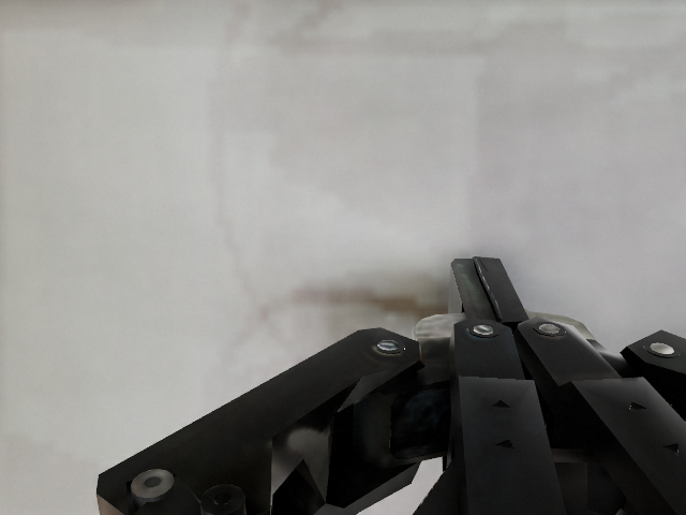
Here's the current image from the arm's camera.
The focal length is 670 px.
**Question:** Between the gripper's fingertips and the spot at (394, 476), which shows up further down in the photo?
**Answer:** The spot at (394, 476) is further down in the photo.

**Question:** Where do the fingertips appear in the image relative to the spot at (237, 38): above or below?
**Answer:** The fingertips appear below the spot at (237, 38) in the image.

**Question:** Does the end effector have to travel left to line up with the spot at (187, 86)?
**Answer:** yes

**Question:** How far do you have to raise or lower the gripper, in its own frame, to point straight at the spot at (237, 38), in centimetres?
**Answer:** For the arm to point straight at the spot at (237, 38), its up/down shift in gripper coordinates is 6 centimetres up.

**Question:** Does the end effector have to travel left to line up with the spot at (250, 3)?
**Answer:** yes

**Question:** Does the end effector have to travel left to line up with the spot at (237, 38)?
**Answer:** yes

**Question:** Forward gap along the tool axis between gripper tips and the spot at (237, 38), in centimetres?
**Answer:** Looks like 5 centimetres.

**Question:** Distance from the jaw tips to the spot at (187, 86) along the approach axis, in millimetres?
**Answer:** Roughly 53 millimetres.

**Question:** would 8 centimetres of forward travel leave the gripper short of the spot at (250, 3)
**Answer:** no

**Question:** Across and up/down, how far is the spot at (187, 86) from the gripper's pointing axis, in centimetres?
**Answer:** Move 8 centimetres left and 4 centimetres up.

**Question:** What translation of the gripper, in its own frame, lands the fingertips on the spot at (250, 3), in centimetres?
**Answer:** Move the gripper 6 centimetres left, 7 centimetres up and 4 centimetres forward.

